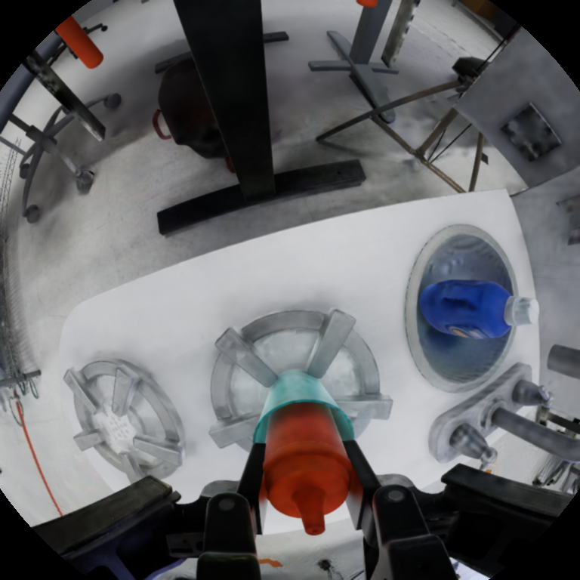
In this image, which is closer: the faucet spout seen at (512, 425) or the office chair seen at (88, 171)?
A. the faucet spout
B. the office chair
A.
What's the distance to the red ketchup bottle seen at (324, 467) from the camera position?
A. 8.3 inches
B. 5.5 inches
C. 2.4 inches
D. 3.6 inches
C.
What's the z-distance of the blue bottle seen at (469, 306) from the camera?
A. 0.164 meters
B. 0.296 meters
A.
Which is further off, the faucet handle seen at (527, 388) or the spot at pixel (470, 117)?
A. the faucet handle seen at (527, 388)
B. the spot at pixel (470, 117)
B.
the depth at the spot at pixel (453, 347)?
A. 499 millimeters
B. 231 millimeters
B.
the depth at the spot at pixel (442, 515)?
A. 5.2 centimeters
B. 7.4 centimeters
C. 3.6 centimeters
C.
